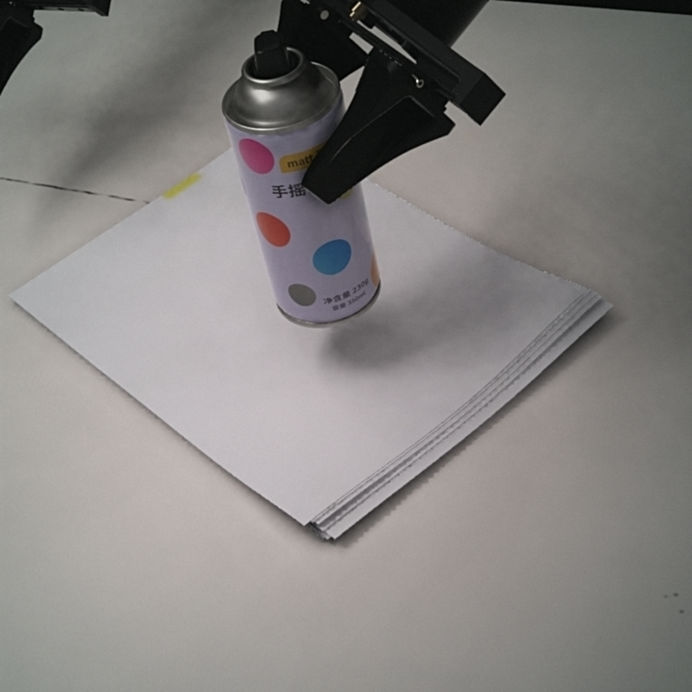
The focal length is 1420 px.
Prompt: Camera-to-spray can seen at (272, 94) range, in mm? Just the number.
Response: 676

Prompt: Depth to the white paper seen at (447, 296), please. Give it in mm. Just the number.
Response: 825

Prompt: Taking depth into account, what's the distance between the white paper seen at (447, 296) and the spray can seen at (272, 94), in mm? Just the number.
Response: 198

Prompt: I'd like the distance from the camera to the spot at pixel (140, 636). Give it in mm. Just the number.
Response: 697

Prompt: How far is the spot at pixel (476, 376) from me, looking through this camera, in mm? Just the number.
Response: 772

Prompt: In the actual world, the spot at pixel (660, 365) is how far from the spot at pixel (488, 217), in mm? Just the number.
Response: 168

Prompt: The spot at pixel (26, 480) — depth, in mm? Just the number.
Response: 789

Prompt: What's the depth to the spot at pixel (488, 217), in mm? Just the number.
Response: 882

